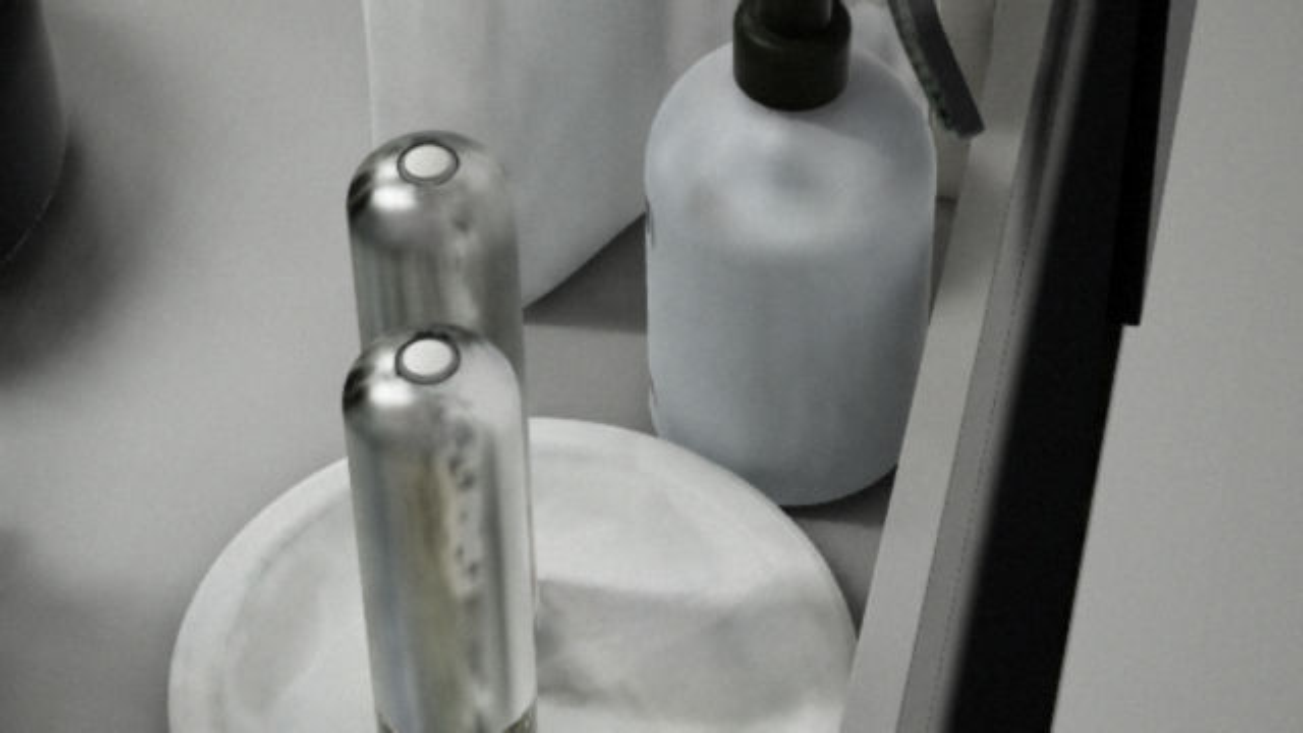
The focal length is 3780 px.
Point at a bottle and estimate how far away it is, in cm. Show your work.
Position in the image: (797, 239)
Edges: (647, 273), (930, 273)
Span in the image = 930 − 647 = 283 px
True span ≈ 9.5 cm
Distance = focal length × true span / span in the image = 3780 × 9.5 / 283 = 126.9 cm
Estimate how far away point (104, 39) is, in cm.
149.6
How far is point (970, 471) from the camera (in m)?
1.284
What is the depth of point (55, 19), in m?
1.505
